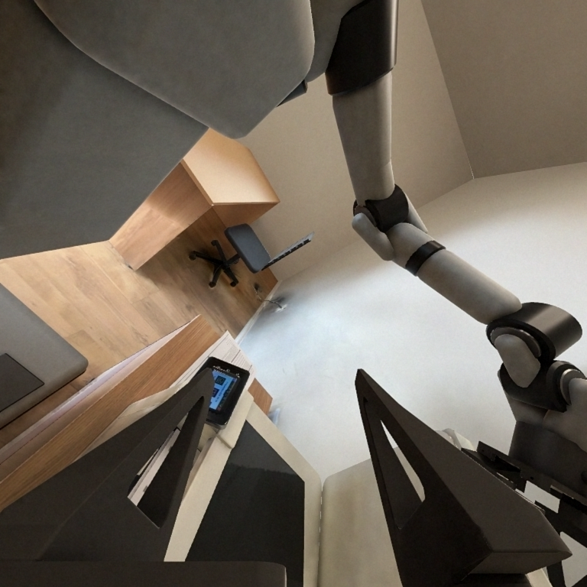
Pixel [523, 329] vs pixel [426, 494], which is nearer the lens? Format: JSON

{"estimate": "pixel [426, 494]"}

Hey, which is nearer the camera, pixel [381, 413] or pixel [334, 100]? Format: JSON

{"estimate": "pixel [381, 413]"}

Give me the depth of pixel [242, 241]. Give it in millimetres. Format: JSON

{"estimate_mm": 1710}

